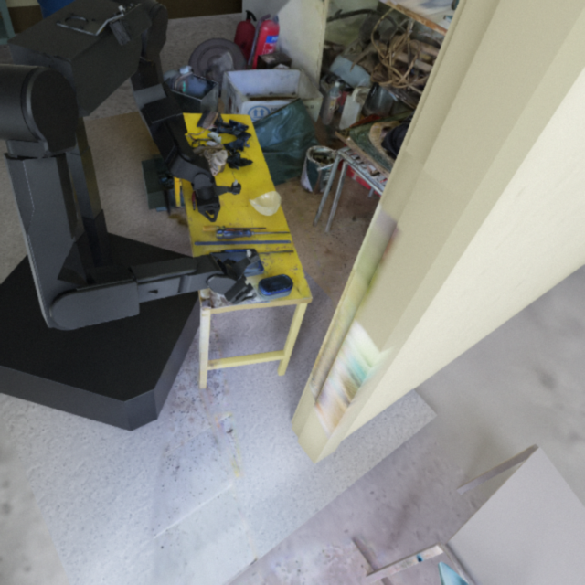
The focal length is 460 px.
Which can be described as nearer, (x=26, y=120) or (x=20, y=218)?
(x=26, y=120)

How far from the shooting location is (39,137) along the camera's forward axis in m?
0.725

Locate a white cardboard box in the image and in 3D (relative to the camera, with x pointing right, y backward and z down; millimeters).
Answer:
(277,93), at (-93, -2831, -1231)

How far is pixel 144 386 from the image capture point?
134.9 centimetres

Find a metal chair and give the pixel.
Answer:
[339,185]

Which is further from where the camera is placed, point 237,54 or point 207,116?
point 237,54

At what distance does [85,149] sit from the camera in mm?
1117

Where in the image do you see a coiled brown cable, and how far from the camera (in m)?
[397, 48], 2.470 m

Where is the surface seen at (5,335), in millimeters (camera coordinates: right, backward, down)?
(-863, -1372, 130)

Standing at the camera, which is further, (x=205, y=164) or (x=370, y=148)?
(x=370, y=148)

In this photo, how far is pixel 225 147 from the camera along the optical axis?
174.6 centimetres

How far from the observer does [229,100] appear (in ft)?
8.418

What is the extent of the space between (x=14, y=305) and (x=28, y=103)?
94.9 centimetres

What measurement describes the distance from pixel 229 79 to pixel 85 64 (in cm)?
201.8

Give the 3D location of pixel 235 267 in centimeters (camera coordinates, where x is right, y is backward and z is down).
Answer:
(-14.6, -116.5, -6.4)

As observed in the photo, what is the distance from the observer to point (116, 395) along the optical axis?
51.84 inches

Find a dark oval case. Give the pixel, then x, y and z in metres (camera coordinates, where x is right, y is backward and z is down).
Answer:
[277, 290], at (-0.044, -1.327, -0.007)

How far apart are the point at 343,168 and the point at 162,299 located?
0.990 m

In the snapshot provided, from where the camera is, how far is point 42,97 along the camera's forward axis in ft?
2.338

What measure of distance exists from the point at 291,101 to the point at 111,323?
166.9 centimetres

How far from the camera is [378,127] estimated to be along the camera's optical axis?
6.249ft
